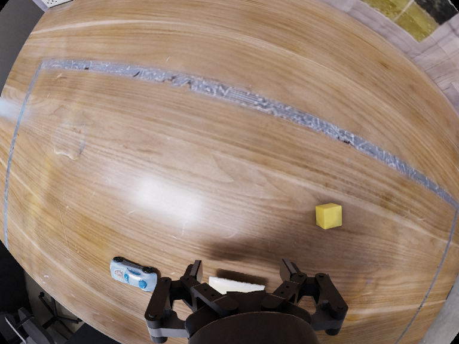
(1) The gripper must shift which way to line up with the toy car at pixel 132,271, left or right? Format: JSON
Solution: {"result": "left"}
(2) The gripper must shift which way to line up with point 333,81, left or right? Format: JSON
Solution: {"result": "right"}
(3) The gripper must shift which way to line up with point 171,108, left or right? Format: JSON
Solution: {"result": "left"}
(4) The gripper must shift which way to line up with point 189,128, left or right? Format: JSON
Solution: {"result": "left"}
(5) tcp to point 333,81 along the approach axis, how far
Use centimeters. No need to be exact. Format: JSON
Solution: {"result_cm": 3}
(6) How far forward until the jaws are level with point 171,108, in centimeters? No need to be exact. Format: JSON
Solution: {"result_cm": 3}
